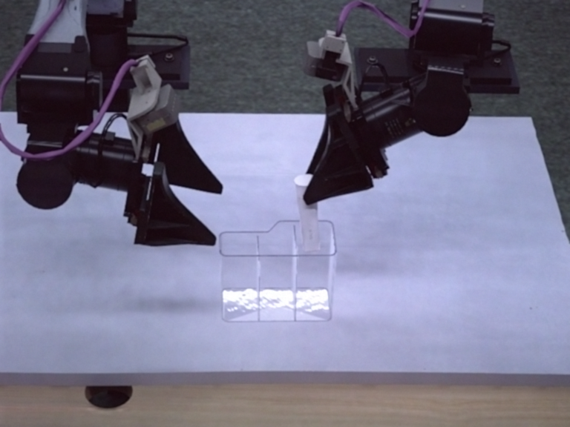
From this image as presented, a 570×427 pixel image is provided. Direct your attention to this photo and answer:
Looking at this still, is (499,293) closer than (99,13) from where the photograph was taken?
Yes

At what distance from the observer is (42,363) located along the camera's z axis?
1616 millimetres

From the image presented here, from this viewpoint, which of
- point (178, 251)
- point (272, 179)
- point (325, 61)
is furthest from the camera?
point (272, 179)

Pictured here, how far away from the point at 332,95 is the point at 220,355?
31.3cm

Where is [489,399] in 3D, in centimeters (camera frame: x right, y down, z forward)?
(22.4, 20.4, 162.6)

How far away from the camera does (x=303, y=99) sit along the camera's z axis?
315.0cm

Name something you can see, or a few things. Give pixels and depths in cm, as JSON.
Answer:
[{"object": "white tube bottle", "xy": [309, 214], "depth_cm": 162.9}, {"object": "clear plastic divided organizer", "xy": [262, 290], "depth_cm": 165.0}]

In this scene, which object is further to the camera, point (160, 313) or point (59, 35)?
point (160, 313)

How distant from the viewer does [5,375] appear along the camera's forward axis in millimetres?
1607

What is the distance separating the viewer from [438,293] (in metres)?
1.73

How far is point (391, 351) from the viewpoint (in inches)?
65.03

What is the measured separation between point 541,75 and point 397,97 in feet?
5.79

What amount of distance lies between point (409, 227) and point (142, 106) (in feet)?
1.50

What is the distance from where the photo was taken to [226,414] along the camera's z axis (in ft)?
5.23

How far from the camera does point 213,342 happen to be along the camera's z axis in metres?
1.65

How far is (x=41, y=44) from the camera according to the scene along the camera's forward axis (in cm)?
153.8

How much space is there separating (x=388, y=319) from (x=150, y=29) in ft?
5.89

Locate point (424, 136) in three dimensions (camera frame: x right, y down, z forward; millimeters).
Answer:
(187, -104, 1982)
